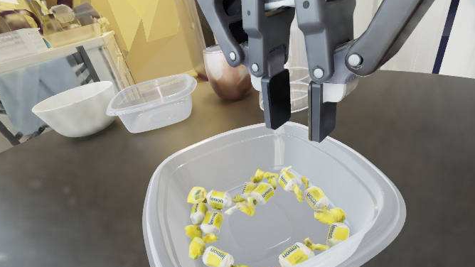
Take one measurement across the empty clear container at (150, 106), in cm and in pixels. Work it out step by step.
Physical span ≈ 15.0 cm
Edges: (108, 115), (190, 95)
Span in the image = sqrt((190 - 108)^2 + (115 - 95)^2) = 84 px
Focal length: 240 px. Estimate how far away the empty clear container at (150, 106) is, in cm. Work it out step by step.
Distance from the camera = focal length * physical span / span in the image = 240 * 15.0 / 84 = 42.9 cm
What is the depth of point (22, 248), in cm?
26.1
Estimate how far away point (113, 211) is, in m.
0.280
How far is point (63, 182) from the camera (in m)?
0.363
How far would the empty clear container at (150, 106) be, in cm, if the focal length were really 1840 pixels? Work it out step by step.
Distance from the camera = focal length * physical span / span in the image = 1840 * 15.0 / 84 = 328.6 cm
